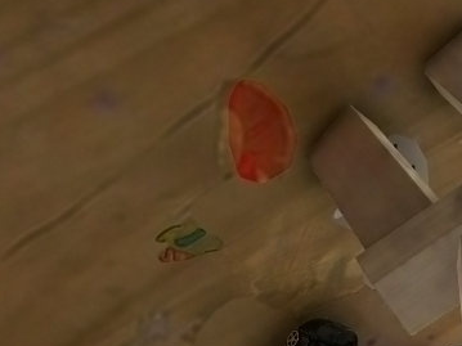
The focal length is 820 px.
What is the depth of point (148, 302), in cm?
30.7
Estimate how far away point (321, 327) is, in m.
0.317
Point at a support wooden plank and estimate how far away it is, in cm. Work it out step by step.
Pixel: (366, 157)
Opposite edges: (330, 195), (397, 149)
Size in pixels = sqrt((397 - 330)^2 + (195 - 149)^2) = 81 px
Physical size: about 2.7 cm
Depth = focal length * physical size / size in pixels = 820 * 2.7 / 81 = 27.3 cm
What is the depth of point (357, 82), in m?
0.284
